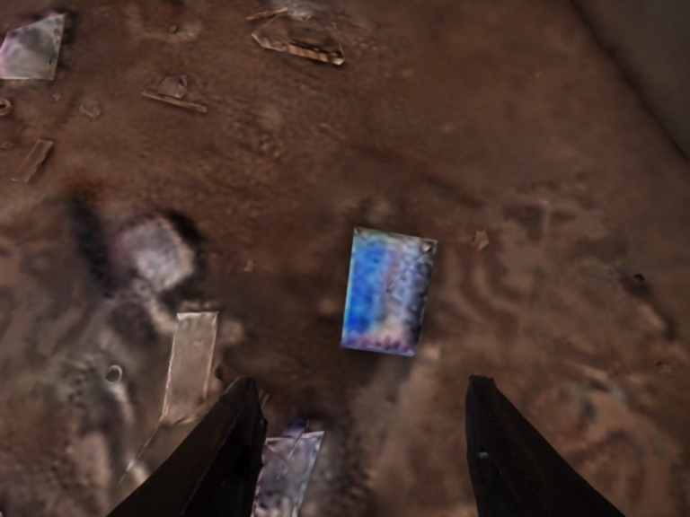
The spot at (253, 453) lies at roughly 9.1 centimeters from the camera.
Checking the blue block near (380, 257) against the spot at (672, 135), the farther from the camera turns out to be the spot at (672, 135).
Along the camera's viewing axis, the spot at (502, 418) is 7.8 centimeters out.
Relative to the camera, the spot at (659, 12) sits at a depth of 14.3 centimeters.
